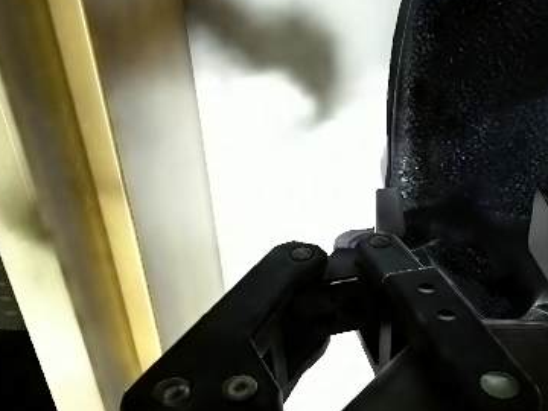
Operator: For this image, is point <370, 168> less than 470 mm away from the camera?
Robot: yes
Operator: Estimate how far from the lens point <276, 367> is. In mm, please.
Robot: That's 106 mm.
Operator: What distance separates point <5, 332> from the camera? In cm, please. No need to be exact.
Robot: The camera is 83 cm from point <5, 332>.
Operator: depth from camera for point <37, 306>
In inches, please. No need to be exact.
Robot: 8 in from the camera.
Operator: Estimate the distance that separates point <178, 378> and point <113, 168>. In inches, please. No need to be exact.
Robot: Estimated: 6 in.
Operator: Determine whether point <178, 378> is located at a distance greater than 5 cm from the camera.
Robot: yes
